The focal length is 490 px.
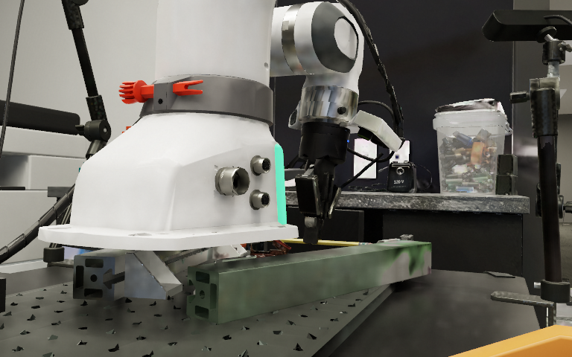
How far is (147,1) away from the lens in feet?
7.424

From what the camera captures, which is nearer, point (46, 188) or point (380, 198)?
point (380, 198)

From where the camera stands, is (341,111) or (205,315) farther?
(341,111)

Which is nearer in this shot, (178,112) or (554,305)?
(178,112)

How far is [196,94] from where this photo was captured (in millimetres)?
409

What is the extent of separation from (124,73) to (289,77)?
860mm

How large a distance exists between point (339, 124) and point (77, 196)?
42.1 cm

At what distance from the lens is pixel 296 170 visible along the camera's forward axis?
4.902ft

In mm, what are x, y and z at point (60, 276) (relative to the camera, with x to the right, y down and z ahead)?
(-278, 121, 600)

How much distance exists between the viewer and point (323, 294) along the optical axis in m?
0.443

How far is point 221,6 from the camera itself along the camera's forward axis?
1.387ft

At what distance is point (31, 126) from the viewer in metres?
1.918

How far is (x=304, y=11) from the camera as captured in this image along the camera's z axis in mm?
638

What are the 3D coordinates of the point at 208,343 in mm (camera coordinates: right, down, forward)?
(-50, 107, 314)

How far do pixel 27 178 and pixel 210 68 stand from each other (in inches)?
69.22

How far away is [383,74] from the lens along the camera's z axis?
0.709 metres

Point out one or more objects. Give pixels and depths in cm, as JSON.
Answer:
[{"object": "yellow pencil", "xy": [345, 243], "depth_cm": 69.9}, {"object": "clear plastic tub", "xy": [479, 149], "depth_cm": 138.7}]

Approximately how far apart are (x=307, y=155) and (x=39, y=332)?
45.1 centimetres
